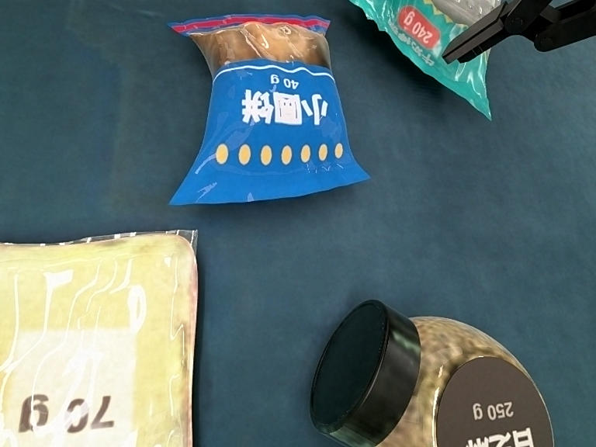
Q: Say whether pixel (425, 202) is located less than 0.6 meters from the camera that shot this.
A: yes
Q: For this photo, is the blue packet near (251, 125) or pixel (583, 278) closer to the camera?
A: the blue packet near (251, 125)
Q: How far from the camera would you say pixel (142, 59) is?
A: 0.216 meters
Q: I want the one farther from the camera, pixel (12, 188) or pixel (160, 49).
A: pixel (160, 49)
